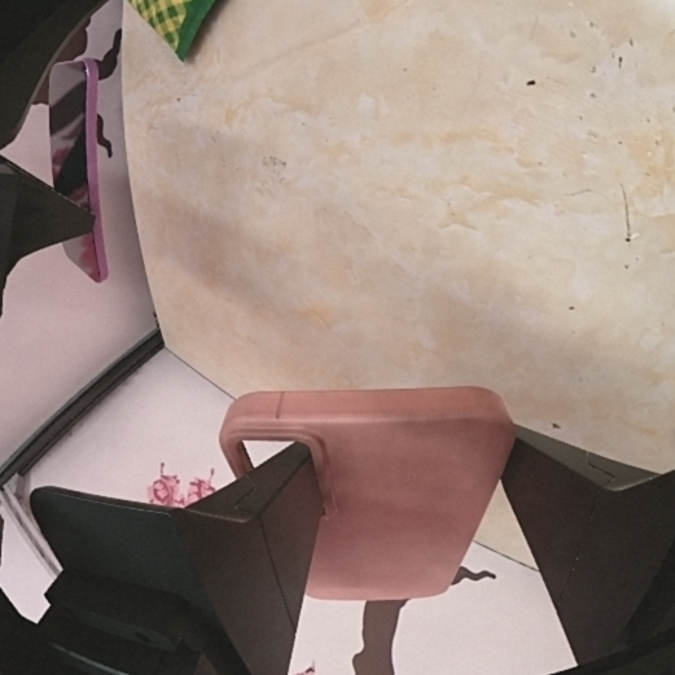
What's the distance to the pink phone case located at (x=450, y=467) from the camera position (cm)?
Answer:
approx. 8.9 cm
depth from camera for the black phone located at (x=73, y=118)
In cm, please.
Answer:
approx. 15.8 cm
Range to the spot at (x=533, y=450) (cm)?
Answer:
approx. 7.7 cm
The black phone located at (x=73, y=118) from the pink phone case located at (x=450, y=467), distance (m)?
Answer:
approx. 0.254 m
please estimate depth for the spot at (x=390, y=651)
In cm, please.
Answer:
approx. 40.1 cm
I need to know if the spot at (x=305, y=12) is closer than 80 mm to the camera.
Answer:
no
